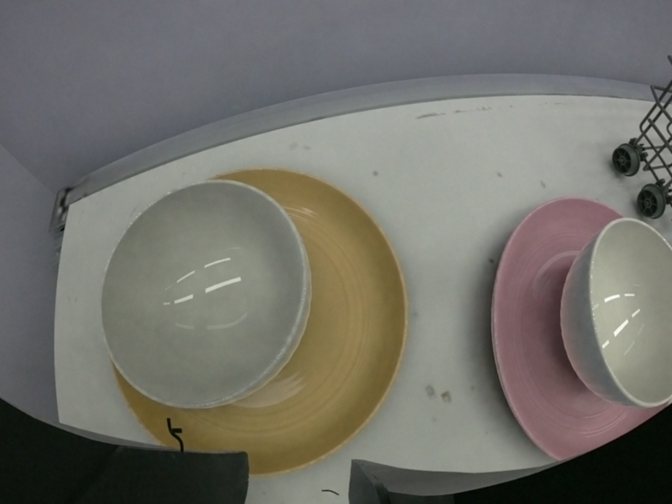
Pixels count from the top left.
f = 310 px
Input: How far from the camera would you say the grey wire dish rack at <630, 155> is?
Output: 0.203 meters
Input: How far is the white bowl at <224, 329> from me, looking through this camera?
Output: 0.182 meters
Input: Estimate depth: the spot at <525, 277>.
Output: 0.193 meters
